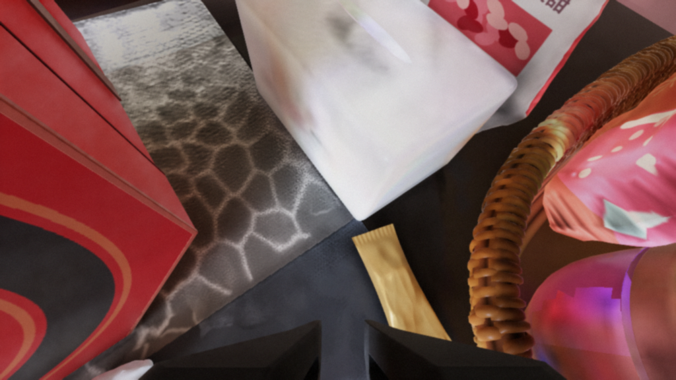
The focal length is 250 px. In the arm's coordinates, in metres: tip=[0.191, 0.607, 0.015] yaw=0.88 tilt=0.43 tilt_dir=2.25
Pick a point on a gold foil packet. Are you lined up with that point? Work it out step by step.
Gold foil packet: pixel (418, 311)
Spot straight below the gripper: (331, 326)
Error right in the picture ≈ 0.056 m
Error up in the picture ≈ 0.009 m
Picture right, in the arm's axes = (cos(yaw), sin(yaw)) = (cos(0.88), sin(0.88)) = (0.637, 0.771)
Picture up, in the arm's axes = (-sin(yaw), cos(yaw)) = (-0.771, 0.637)
Move = error right × picture right + error up × picture up = 0.056 × (0.637, 0.771) + 0.009 × (-0.771, 0.637) = (0.029, 0.049) m
Target = tip + move = (0.191, 0.607) + (0.029, 0.049) = (0.220, 0.656) m
Distance to move = √(0.029² + 0.049²) = 0.057 m
Lined up (within 0.02 m)? 0.057 ≥ 0.02, so no
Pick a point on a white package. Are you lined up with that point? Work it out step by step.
White package: pixel (366, 95)
Spot straight below the gripper: (331, 326)
Error right in the picture ≈ 0.010 m
Error up in the picture ≈ 0.110 m
Picture right, in the arm's axes = (cos(yaw), sin(yaw)) = (cos(0.88), sin(0.88)) = (0.637, 0.771)
Picture up, in the arm's axes = (-sin(yaw), cos(yaw)) = (-0.771, 0.637)
Move = error right × picture right + error up × picture up = 0.010 × (0.637, 0.771) + 0.110 × (-0.771, 0.637) = (-0.078, 0.078) m
Target = tip + move = (0.191, 0.607) + (-0.078, 0.078) = (0.113, 0.685) m
Distance to move = √((-0.078)² + 0.078²) = 0.110 m
Lined up (within 0.02 m)? 0.110 ≥ 0.02, so no
